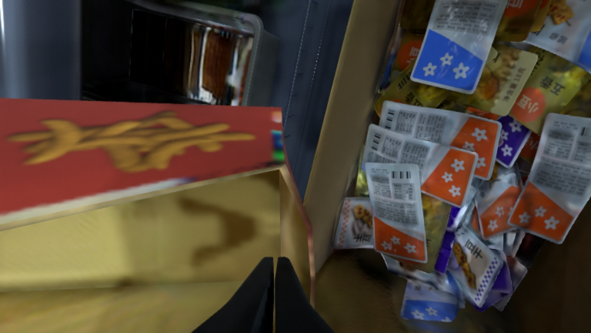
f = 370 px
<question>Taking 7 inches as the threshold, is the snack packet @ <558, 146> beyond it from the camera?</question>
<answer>yes</answer>
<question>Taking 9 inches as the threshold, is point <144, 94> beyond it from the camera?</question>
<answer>yes</answer>
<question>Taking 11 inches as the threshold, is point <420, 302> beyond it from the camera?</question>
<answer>yes</answer>
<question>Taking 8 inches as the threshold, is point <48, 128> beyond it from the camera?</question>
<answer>no</answer>
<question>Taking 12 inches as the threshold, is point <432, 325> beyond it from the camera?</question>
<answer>yes</answer>
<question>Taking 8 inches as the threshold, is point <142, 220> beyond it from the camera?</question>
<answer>no</answer>
